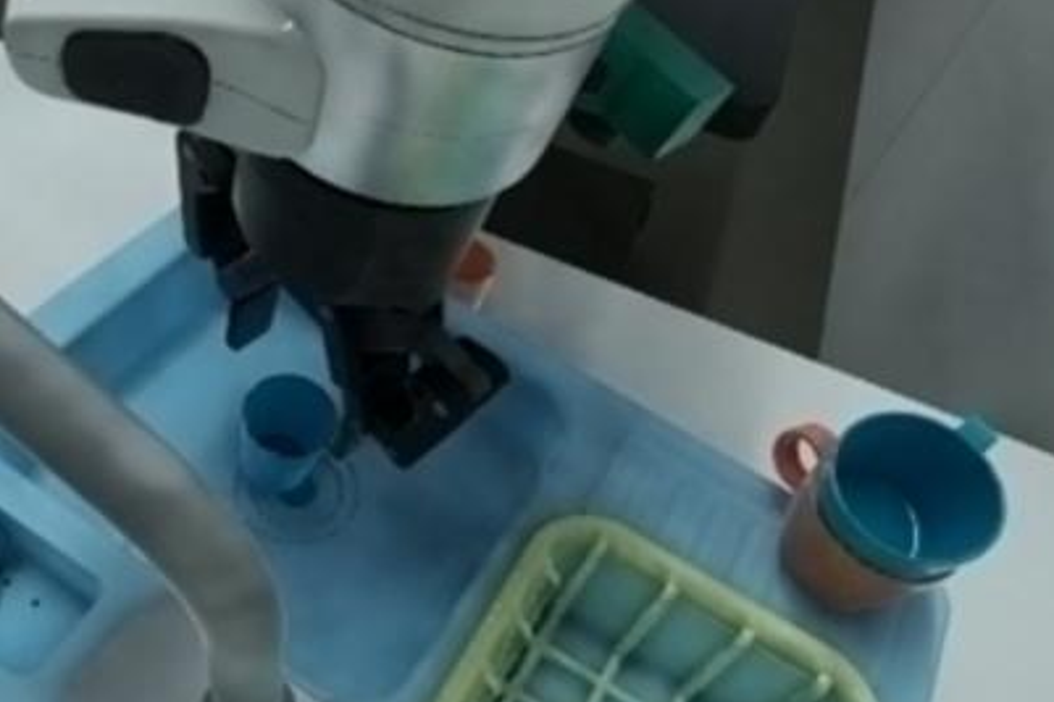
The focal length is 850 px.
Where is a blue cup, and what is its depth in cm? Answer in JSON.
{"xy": [897, 514], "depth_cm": 33.2}
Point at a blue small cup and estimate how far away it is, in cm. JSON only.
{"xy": [293, 421], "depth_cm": 40.5}
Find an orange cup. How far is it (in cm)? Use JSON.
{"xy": [847, 574], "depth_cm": 30.6}
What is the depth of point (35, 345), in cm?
15.2
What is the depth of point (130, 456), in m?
0.151
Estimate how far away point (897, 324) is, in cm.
118.9
